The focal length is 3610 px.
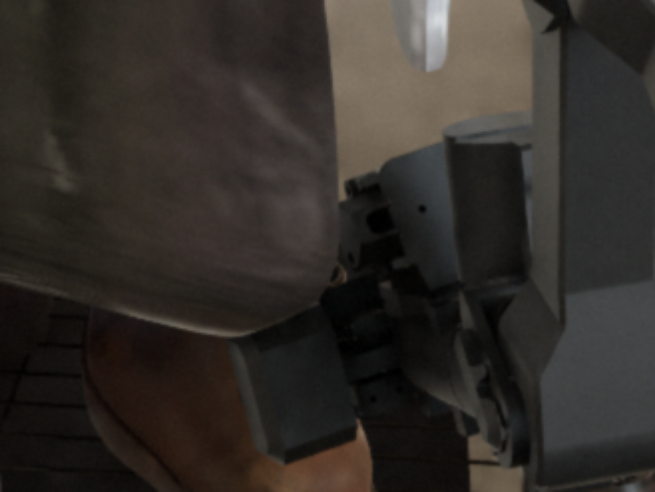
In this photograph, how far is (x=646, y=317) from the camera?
1342 mm

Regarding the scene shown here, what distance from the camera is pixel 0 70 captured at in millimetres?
1484

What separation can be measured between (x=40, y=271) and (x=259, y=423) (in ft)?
0.37

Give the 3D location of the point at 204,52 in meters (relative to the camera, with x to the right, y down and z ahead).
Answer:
(-0.048, -0.075, 1.414)

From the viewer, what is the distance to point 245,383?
151.0cm

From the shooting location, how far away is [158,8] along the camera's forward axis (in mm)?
1420

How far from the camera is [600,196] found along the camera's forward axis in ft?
4.31

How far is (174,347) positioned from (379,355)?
0.25 m

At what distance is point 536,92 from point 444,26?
0.708 ft

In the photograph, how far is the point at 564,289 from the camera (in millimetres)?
1329

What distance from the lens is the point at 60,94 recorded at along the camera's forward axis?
1470 mm

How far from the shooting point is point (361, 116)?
7.187ft

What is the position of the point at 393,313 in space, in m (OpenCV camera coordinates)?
(0.027, 0.028, 1.507)

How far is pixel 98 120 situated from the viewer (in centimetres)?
146.2

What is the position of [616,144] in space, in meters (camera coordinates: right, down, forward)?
(0.104, -0.037, 1.303)
